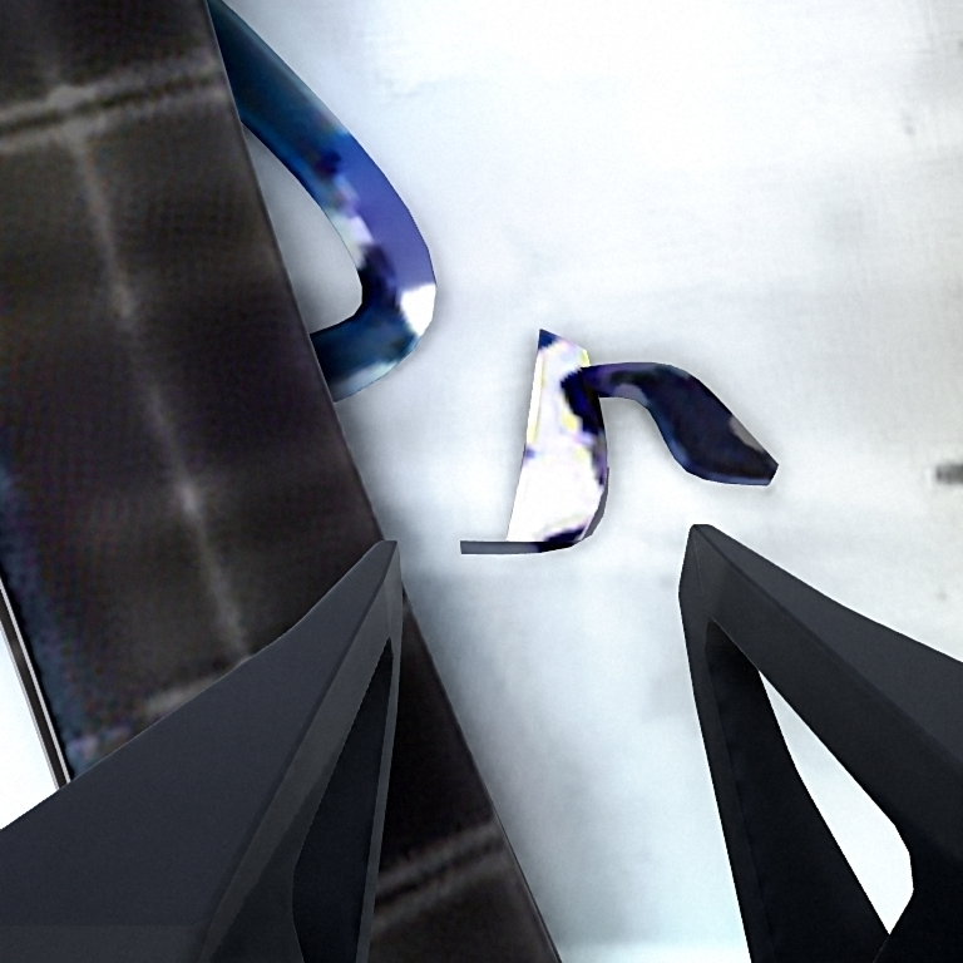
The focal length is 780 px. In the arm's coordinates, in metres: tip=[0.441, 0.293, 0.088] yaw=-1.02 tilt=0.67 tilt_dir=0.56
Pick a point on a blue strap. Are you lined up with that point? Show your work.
Blue strap: pixel (273, 90)
Where the gripper would land if it went straight down: (525, 556)
Error right in the image ≈ -0.055 m
Error up in the image ≈ 0.100 m
Image right, in the arm's axes = (cos(yaw), sin(yaw)) = (cos(-1.02), sin(-1.02)) = (0.523, -0.852)
Image up, in the arm's axes = (-sin(yaw), cos(yaw)) = (0.852, 0.523)
Move = error right * image right + error up * image up = -0.055 * (0.523, -0.852) + 0.100 * (0.852, 0.523) = (0.056, 0.099) m
Goal = tip + move = (0.441, 0.293) + (0.056, 0.099) = (0.497, 0.392) m
Distance to move = sqrt(0.056^2 + 0.099^2) = 0.114 m
Lined up (within 0.02 m)? 0.114 >= 0.02, so no
